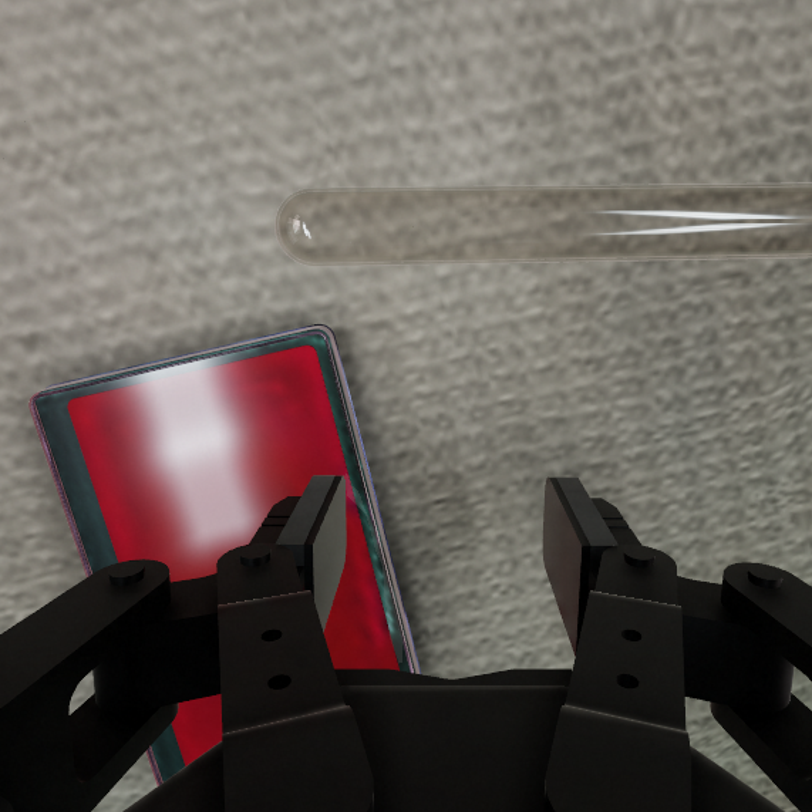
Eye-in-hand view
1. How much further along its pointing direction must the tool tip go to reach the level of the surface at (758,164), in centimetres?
5.1
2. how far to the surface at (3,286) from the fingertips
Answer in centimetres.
13.4
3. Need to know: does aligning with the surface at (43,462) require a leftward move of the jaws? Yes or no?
yes
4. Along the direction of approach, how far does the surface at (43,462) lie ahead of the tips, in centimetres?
4.0
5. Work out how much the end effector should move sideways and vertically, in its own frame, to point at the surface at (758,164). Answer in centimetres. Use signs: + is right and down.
[8.8, -8.3]
